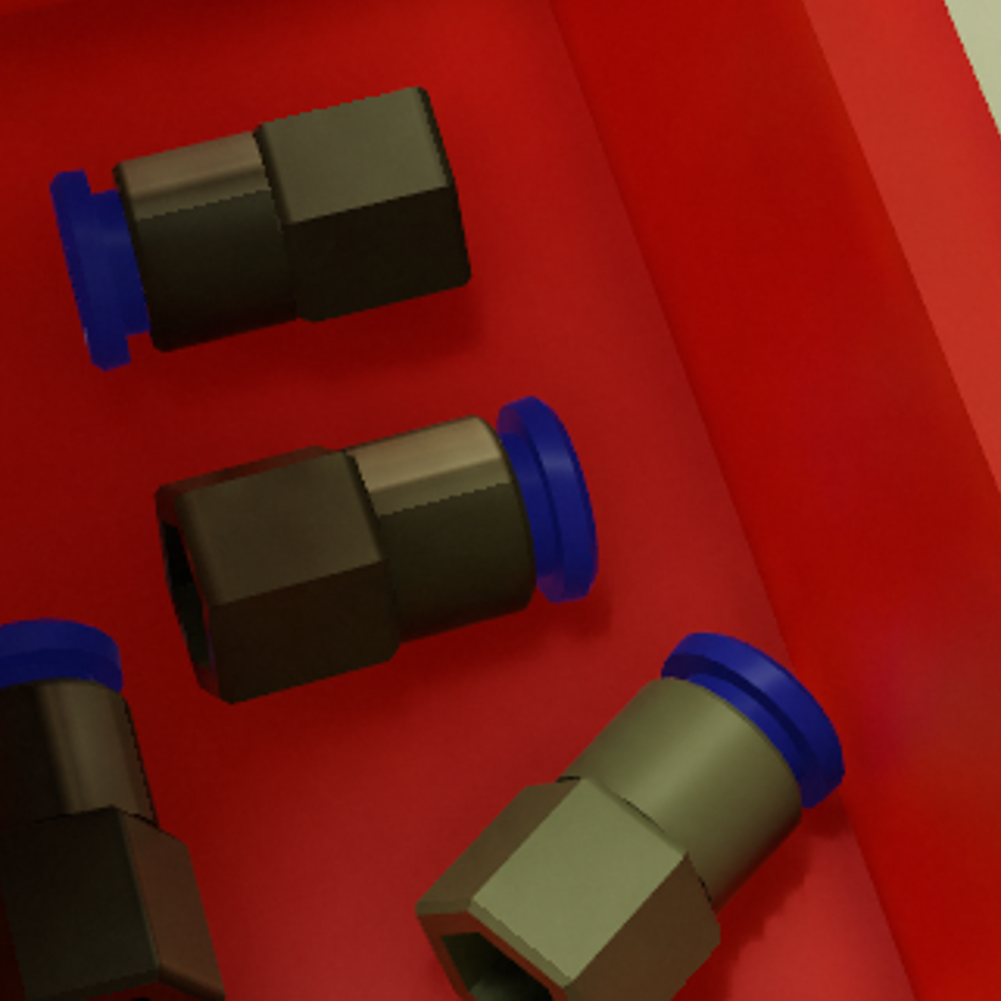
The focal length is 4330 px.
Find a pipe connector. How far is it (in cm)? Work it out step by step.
Pixel: (622, 877)
Endpoints: (563, 773), (719, 930)
Apparent size = sqrt((719 - 563)^2 + (930 - 773)^2) = 221 px
Actual size ≈ 1.5 cm
Depth = focal length * actual size / apparent size = 4330 * 1.5 / 221 = 29.4 cm
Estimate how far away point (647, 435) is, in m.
0.333
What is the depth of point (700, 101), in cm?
31.0
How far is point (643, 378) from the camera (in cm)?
33.5
